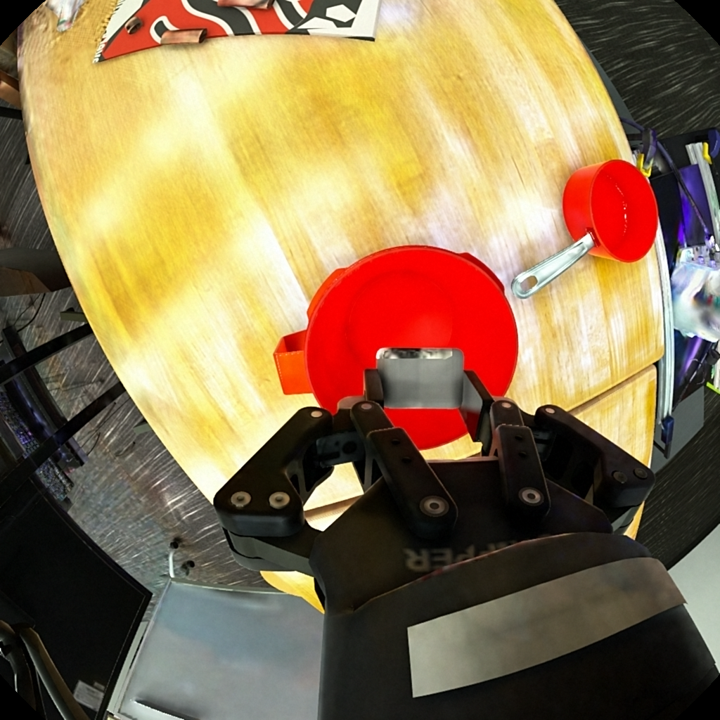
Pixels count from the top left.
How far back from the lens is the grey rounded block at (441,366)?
15.5 centimetres

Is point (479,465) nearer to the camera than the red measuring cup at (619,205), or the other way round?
point (479,465)

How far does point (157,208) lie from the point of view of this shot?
23.6 centimetres

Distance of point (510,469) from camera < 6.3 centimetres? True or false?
false

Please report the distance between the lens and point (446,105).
20.6 centimetres

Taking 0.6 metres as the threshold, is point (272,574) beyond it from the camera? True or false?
true

